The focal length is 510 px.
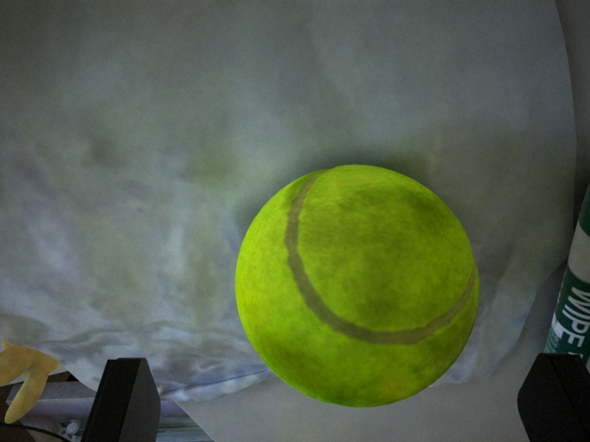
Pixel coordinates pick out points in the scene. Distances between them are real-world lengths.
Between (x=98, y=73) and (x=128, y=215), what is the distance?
1.81 inches

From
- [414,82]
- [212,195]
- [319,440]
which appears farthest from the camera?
[319,440]

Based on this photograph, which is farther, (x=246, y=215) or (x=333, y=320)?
(x=246, y=215)

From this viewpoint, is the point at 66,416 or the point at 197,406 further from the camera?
the point at 66,416

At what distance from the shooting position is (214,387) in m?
0.219

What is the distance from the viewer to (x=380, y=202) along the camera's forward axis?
114 millimetres

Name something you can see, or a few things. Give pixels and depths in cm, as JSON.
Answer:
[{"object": "tennis ball", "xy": [353, 239], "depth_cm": 10.9}]

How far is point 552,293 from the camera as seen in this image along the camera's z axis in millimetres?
189

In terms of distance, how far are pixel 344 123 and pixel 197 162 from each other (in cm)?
4.3

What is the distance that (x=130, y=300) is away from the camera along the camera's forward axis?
0.175 metres

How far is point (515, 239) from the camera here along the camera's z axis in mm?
168

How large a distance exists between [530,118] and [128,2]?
0.108 m

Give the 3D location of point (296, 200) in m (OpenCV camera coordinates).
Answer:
(0.000, -0.005, 0.121)

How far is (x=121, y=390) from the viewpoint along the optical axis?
10.2 cm

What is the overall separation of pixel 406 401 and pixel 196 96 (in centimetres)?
17.7

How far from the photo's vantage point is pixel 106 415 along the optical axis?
0.319 ft

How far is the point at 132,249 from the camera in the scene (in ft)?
0.538

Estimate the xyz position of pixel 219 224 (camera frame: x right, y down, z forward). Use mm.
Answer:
(-24, 1, 162)
